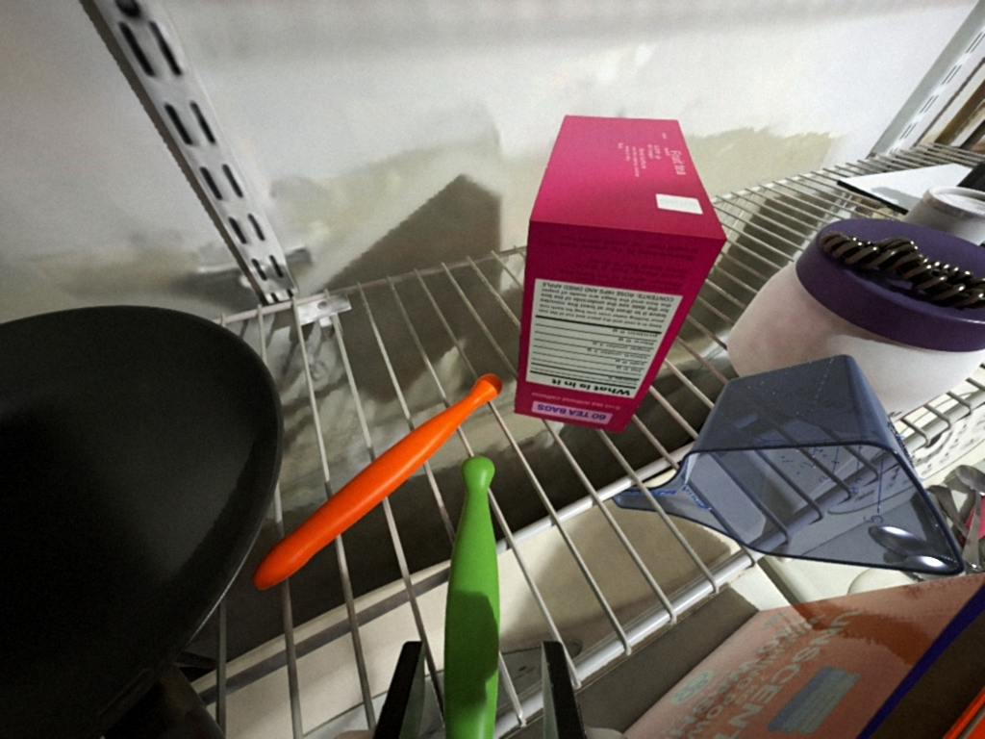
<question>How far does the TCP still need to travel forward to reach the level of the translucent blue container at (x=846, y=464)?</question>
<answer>approximately 2 in</answer>
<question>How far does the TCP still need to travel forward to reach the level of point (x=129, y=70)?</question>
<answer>approximately 3 in</answer>
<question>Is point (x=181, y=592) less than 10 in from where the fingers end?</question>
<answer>yes</answer>
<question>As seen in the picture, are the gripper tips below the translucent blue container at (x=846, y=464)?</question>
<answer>yes</answer>
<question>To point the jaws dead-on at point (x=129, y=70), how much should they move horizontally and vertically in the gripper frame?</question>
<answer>left by 8 in / up by 10 in</answer>
